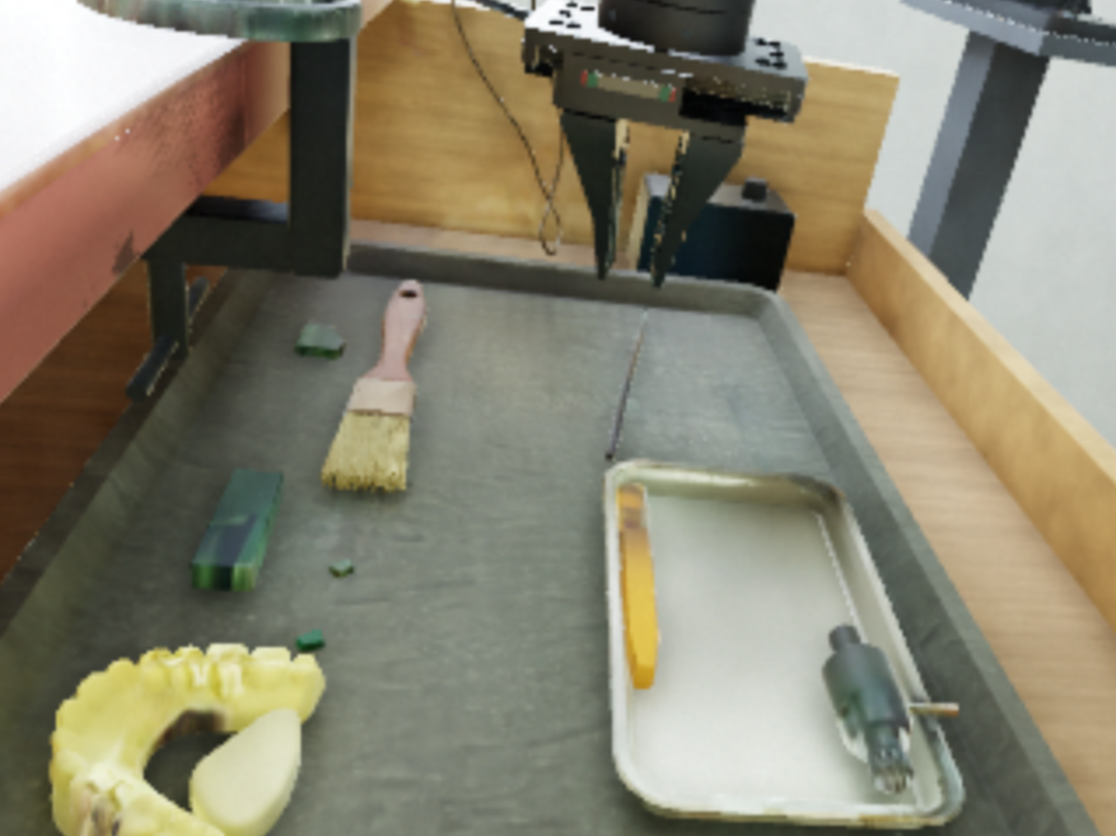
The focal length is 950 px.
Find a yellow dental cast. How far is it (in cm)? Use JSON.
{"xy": [103, 711], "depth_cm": 22.9}
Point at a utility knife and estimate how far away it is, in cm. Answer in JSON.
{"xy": [634, 610], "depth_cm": 29.3}
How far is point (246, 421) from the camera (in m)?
0.366
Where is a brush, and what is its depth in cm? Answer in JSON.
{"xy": [390, 421], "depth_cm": 36.9}
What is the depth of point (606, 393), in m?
0.434
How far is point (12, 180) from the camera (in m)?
0.124
